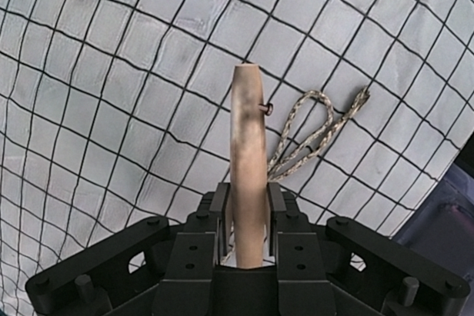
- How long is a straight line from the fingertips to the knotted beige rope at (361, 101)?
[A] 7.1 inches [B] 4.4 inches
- A
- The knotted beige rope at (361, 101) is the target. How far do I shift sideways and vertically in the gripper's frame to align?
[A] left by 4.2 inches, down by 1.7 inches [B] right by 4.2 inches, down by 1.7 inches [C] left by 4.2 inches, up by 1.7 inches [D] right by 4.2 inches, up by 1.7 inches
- D
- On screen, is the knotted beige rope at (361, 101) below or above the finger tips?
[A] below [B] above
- B
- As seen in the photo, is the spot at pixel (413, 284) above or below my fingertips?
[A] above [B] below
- B
